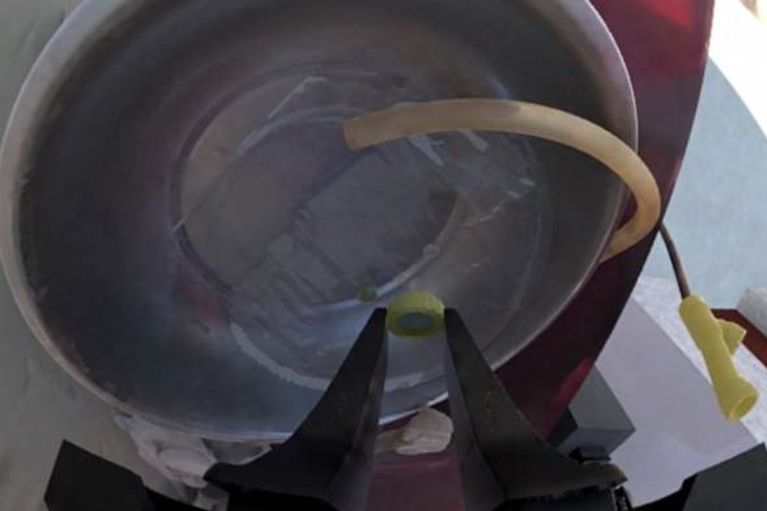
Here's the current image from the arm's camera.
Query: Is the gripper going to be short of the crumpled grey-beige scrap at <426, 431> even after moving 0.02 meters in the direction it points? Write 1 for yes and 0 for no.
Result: 1
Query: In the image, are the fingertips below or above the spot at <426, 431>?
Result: above
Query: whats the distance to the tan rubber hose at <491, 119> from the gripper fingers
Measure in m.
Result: ~0.09 meters
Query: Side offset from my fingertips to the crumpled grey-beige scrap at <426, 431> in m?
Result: right by 0.01 meters
